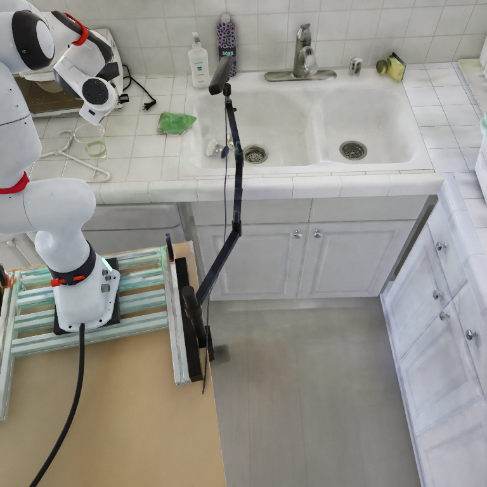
Operator: Let's figure out how wide the green cloth at x=166, y=127 is. Use m.
Robot: 0.12m
Operator: What's the z-distance of the sink cabinet door at x=329, y=246 from the camera, in m?
Robot: 1.69m
Operator: Next, the distance between the clear plastic cup at x=95, y=148 and the green cloth at x=166, y=127. Use m.
Robot: 0.27m
